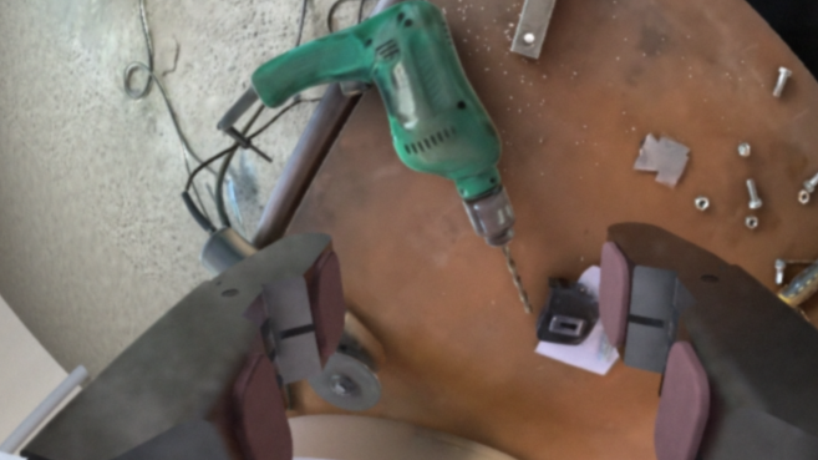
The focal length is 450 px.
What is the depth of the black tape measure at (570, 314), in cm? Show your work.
Real size ~ 6.5 cm
Opposite edges: (542, 306), (597, 322)
Size in pixels = sqrt((597 - 542)**2 + (322 - 306)**2) = 57 px
Depth = focal length * real size / size in pixels = 450 * 6.5 / 57 = 51.3 cm
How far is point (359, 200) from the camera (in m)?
0.48
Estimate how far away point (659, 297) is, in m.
0.11
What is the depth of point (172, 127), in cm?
129.7
